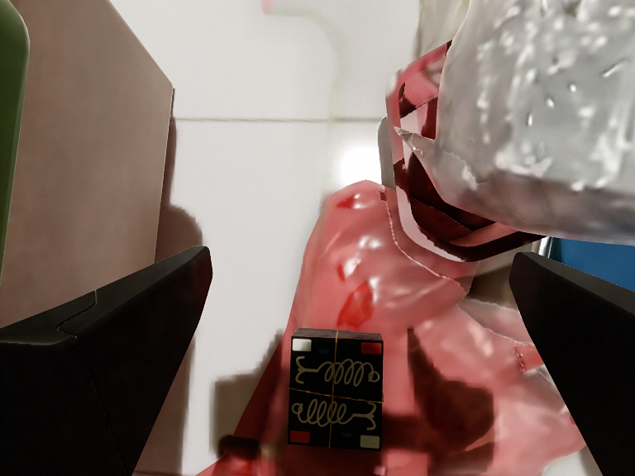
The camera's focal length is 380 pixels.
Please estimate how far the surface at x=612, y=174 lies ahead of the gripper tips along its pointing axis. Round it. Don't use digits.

two inches

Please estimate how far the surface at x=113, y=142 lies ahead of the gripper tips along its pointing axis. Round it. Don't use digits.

six inches

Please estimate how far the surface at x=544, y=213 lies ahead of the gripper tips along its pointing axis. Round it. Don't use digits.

two inches

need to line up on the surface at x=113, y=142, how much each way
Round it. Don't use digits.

six inches left, zero inches up

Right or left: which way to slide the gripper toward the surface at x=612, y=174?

right

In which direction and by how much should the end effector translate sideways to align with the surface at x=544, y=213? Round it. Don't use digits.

three inches right

